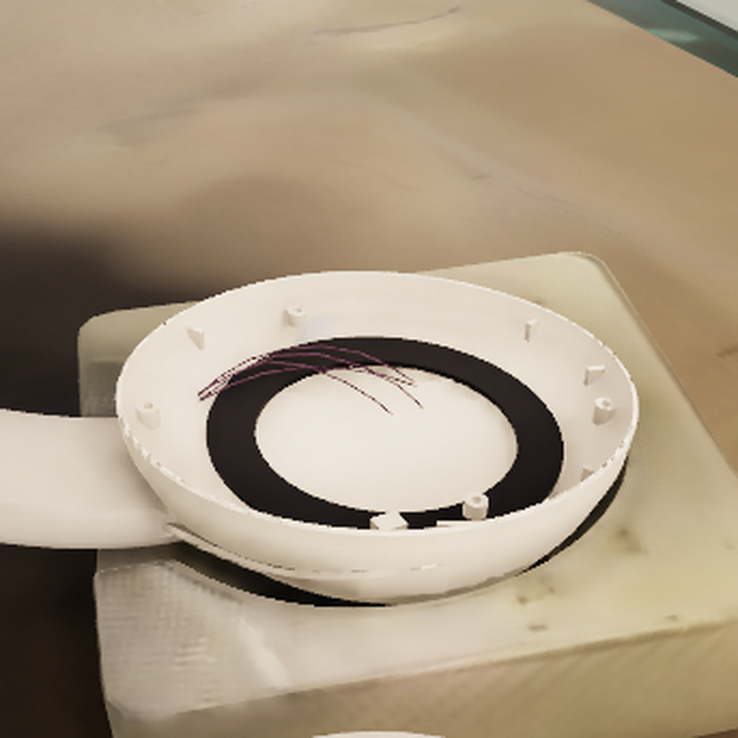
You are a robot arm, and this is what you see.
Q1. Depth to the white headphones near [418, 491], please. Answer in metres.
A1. 0.22

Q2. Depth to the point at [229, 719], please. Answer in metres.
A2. 0.18

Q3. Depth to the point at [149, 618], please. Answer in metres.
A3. 0.19

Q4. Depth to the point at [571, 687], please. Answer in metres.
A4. 0.20

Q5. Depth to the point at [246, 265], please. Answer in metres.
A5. 0.34

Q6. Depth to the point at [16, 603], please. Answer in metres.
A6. 0.24

